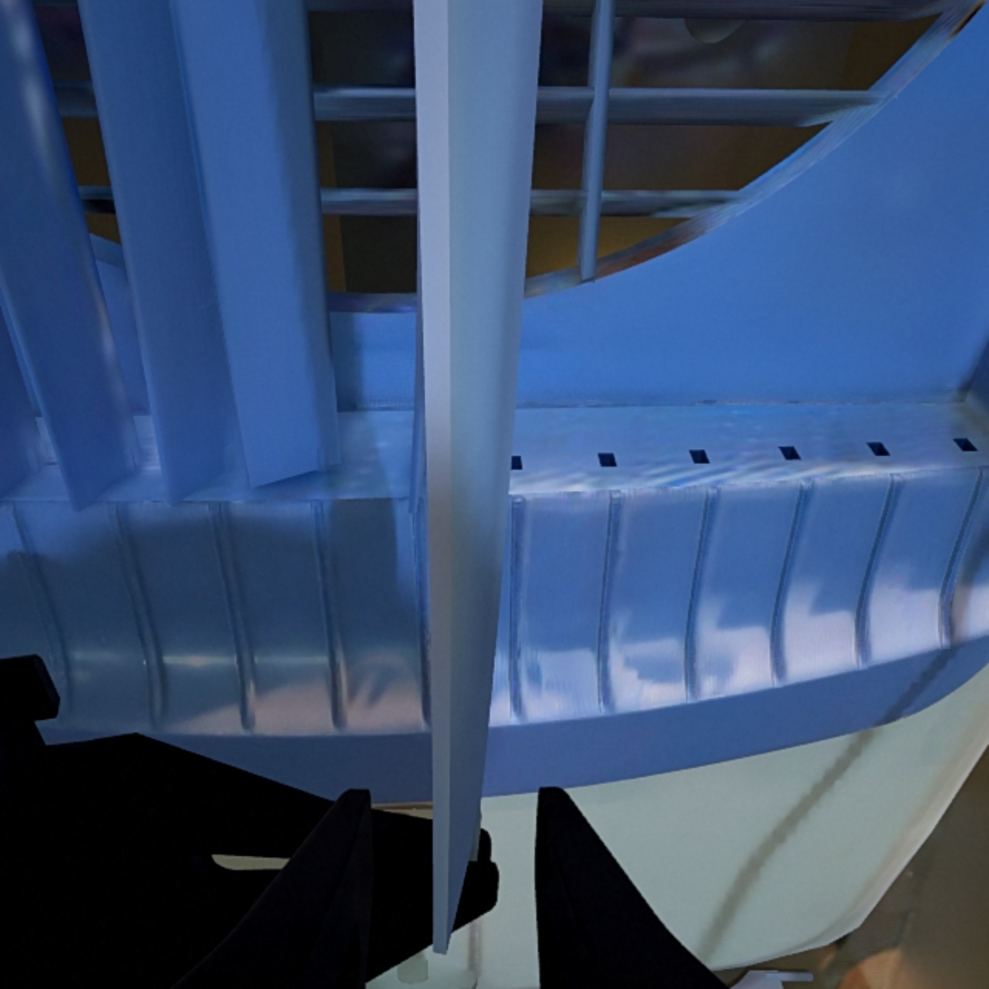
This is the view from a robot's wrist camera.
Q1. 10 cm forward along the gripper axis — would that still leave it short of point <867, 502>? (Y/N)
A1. Y

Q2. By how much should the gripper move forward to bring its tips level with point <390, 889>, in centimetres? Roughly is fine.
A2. 4 cm

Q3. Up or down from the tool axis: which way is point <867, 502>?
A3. down

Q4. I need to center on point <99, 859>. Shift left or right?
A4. left

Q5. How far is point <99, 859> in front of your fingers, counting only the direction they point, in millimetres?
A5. 38 mm

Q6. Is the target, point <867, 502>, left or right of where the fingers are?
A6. right

